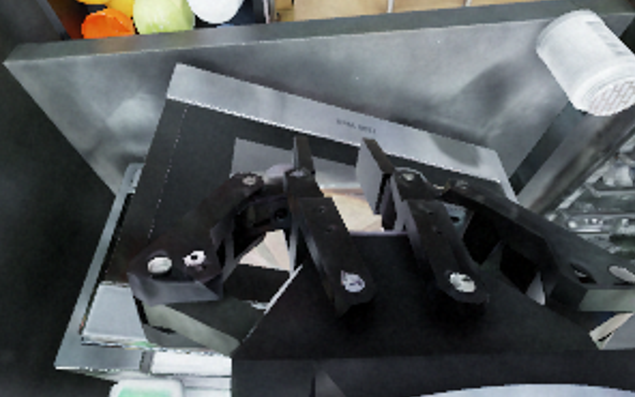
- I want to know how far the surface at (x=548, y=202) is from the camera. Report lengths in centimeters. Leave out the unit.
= 54.2
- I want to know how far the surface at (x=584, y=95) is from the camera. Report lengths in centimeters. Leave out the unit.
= 34.2
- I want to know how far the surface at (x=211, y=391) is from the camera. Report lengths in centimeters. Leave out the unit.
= 47.7
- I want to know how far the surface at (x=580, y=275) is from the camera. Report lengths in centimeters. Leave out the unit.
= 9.9
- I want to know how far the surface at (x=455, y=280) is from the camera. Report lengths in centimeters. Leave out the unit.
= 8.3
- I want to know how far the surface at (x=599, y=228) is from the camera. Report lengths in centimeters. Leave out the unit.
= 66.1
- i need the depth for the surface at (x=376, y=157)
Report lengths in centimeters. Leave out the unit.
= 15.3
